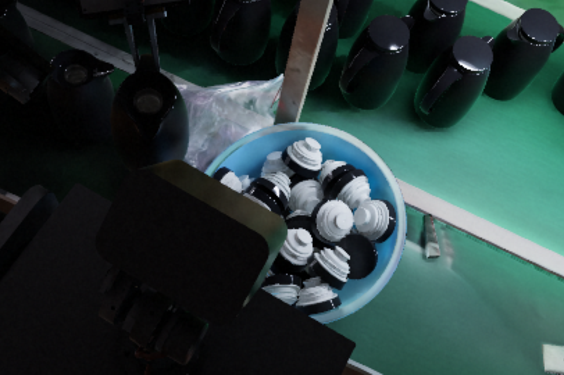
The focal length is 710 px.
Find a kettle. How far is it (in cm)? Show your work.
Location: (147, 104)
Endpoints: (109, 117), (184, 103)
Apparent size = √((184 − 109)² + (117 − 103)²) = 76 px
Physical size ≈ 10.8 cm
Distance from the camera = focal length × physical size ÷ apparent size = 710 × 10.8 ÷ 76 = 100.9 cm
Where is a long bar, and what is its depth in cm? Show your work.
Location: (292, 100)
Endpoints: (290, 45), (317, 52)
Apparent size = √((317 − 290)² + (52 − 45)²) = 28 px
Physical size ≈ 4.5 cm
Distance from the camera = focal length × physical size ÷ apparent size = 710 × 4.5 ÷ 28 = 114.1 cm
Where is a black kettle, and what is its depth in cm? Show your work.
Location: (242, 18)
Endpoints: (212, 20), (270, 27)
Apparent size = √((270 − 212)² + (27 − 20)²) = 58 px
Physical size ≈ 11.5 cm
Distance from the camera = focal length × physical size ÷ apparent size = 710 × 11.5 ÷ 58 = 140.8 cm
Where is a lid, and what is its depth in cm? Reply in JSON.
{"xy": [263, 184], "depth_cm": 121.9}
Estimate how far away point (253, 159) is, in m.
1.320
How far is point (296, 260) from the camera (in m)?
1.184
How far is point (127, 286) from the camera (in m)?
0.492
